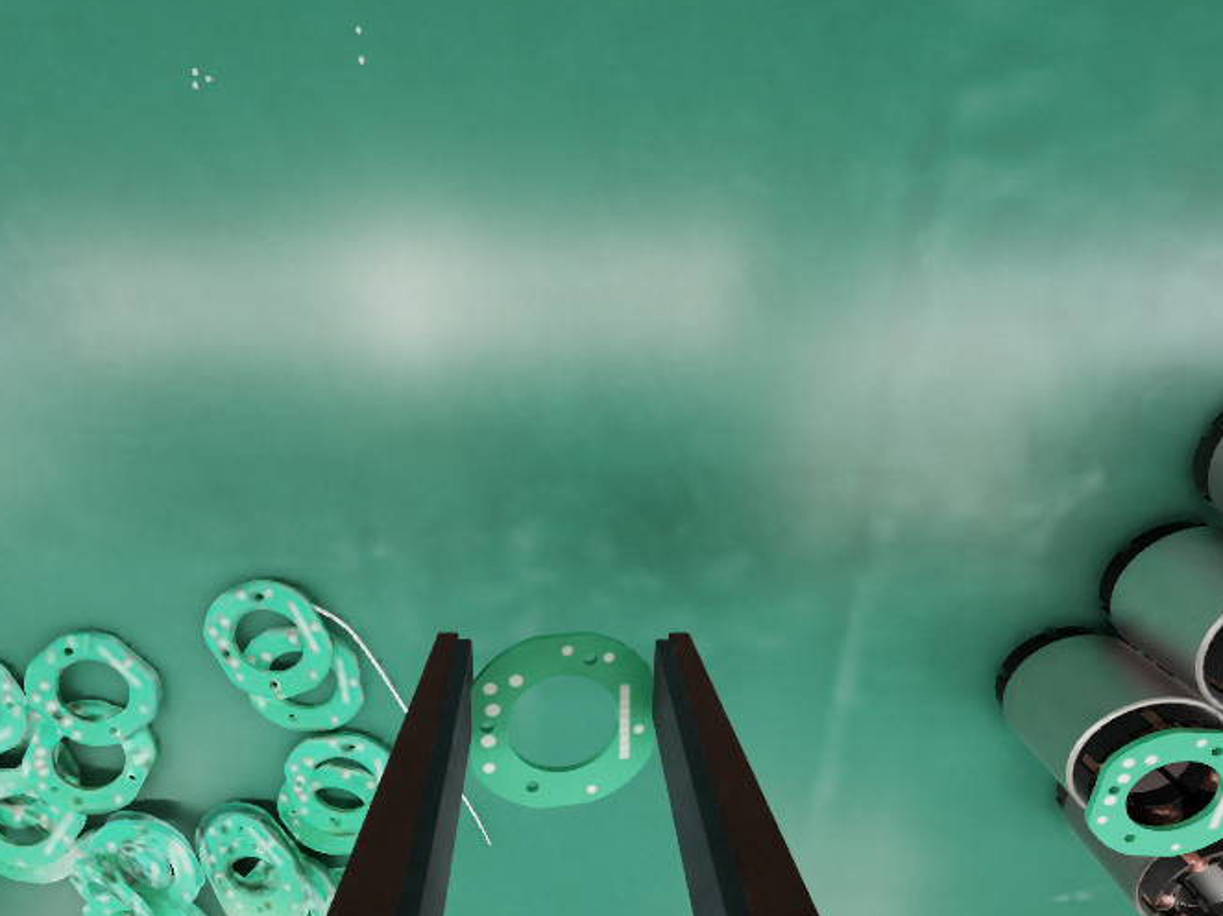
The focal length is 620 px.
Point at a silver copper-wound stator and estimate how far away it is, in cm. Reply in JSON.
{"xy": [1103, 699], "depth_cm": 17.4}
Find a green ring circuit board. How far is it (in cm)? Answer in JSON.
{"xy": [547, 660], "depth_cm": 12.8}
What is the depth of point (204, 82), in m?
0.160
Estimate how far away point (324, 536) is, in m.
0.200
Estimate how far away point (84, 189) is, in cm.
16.9
